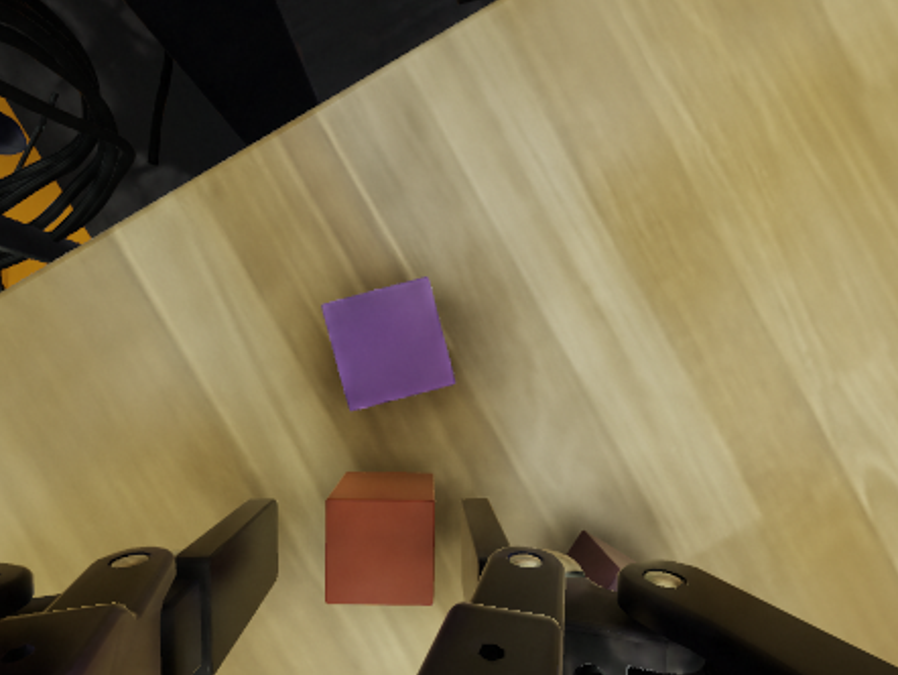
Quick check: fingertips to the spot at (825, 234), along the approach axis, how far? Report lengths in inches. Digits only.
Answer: 0.5
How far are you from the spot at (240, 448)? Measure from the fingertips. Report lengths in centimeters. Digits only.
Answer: 4.5
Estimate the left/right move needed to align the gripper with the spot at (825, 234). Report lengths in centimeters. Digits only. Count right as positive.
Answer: 12.6
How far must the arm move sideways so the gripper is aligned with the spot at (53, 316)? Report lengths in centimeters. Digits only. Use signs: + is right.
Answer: -9.1
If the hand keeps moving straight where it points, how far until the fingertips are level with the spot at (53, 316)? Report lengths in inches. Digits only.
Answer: 0.5
